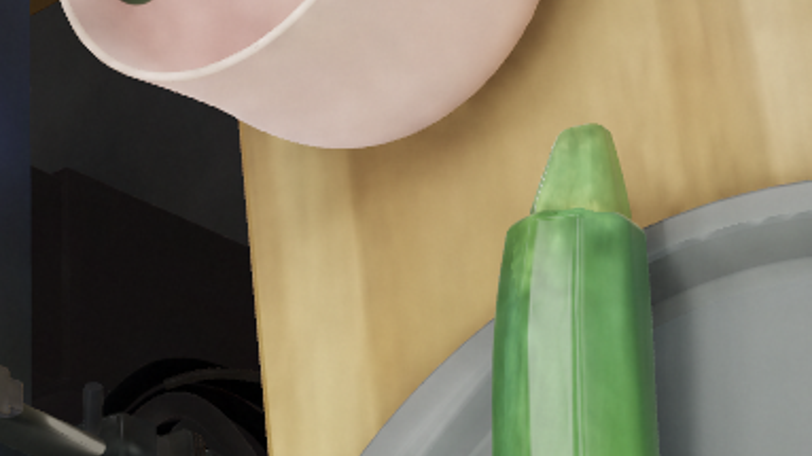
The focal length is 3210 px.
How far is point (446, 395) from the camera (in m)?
0.844
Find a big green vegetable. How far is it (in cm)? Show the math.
Location: (573, 259)
Endpoints: (496, 292), (650, 292)
Size in pixels = 650 - 496 = 154 px
True size ~ 3.8 cm
Depth = focal length * true size / size in pixels = 3210 * 3.8 / 154 = 79.2 cm
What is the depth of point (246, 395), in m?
1.082
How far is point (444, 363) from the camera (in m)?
0.848
